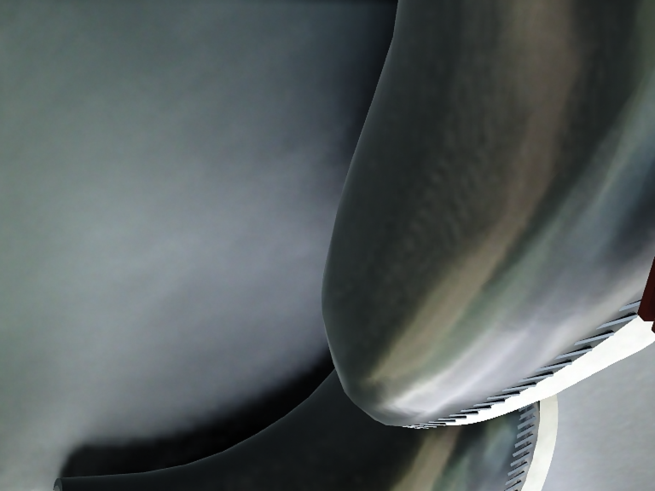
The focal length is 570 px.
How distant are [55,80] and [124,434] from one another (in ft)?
0.549

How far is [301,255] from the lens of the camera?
19.4 centimetres

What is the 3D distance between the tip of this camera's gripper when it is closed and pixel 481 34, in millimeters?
39

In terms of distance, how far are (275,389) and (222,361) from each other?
0.031 m

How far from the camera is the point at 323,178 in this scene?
0.570ft

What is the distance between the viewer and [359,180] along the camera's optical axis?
0.433ft

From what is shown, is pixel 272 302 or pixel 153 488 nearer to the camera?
pixel 272 302

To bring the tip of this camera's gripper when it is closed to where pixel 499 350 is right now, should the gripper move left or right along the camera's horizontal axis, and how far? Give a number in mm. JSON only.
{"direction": "right", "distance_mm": 31}

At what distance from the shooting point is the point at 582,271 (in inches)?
3.48

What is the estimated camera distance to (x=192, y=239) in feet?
0.600

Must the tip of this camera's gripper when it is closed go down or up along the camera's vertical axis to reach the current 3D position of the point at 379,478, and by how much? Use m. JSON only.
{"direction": "down", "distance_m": 0.071}

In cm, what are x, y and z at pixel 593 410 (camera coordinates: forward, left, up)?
(29.9, -13.9, -8.6)

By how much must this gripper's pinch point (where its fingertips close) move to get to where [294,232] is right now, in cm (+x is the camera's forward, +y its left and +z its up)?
(10.7, 1.0, 0.4)

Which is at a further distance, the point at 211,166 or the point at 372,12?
the point at 211,166

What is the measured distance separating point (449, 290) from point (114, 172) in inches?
4.18

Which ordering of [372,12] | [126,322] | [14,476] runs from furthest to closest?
[14,476] > [126,322] > [372,12]

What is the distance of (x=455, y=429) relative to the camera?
14.8cm

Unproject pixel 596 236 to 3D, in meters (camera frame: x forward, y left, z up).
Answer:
(0.084, -0.040, 0.001)

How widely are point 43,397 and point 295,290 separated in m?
0.112

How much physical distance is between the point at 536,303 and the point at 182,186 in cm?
11.1

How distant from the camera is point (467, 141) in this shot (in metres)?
0.093

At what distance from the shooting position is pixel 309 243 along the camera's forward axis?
0.191 m

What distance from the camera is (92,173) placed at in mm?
161

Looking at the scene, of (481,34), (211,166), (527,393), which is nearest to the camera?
(481,34)

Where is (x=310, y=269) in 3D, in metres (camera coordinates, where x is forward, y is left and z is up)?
(0.199, 0.006, -0.008)

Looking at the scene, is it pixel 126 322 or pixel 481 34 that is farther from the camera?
pixel 126 322
